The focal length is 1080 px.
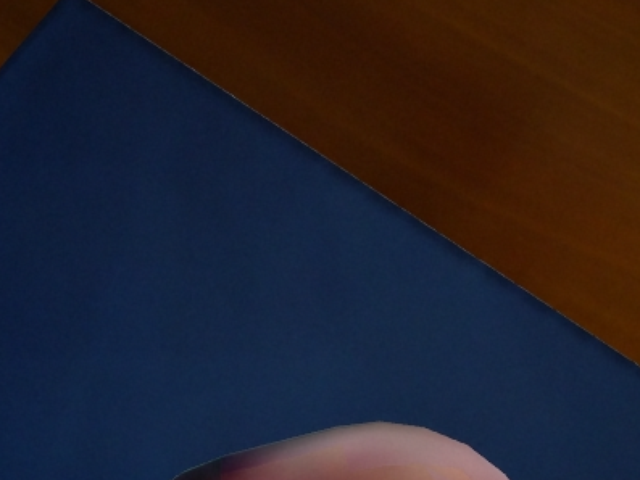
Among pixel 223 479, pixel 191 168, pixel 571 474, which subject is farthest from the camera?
pixel 191 168

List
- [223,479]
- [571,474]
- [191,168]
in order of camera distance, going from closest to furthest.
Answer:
[223,479]
[571,474]
[191,168]

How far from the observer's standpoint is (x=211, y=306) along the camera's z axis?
19.2 centimetres

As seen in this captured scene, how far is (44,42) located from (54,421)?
0.236 feet

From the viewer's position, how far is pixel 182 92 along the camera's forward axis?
20.5cm

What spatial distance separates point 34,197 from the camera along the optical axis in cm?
20.1

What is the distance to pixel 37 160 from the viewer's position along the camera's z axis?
0.665ft

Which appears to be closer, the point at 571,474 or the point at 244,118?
the point at 571,474

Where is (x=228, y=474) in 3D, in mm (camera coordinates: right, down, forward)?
(-7, 18, 82)

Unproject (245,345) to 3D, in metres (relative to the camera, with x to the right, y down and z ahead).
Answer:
(-0.013, 0.019, 0.190)

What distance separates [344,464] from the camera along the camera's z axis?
80mm

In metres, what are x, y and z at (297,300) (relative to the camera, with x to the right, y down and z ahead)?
(-0.004, 0.011, 0.192)

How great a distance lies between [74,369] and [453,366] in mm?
66

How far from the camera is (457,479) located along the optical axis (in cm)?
7.9

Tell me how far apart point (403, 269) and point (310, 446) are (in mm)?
110

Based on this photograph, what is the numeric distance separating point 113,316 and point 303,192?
4.0 centimetres

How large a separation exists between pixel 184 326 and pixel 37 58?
0.060 metres

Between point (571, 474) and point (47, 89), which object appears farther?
point (47, 89)

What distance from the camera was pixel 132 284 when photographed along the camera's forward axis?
195mm

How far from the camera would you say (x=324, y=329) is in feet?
0.623

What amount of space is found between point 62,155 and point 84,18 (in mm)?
28

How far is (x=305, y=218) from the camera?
0.196 metres

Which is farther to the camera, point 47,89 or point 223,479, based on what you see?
point 47,89
